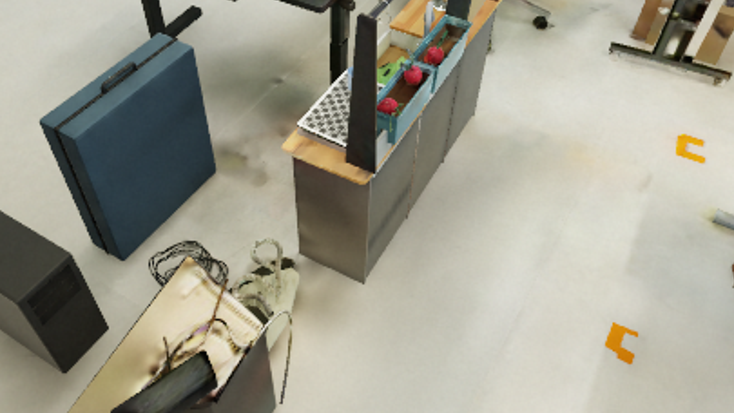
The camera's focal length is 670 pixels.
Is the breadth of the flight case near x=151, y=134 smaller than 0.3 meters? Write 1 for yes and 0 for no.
0
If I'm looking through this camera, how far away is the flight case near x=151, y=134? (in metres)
2.24 meters
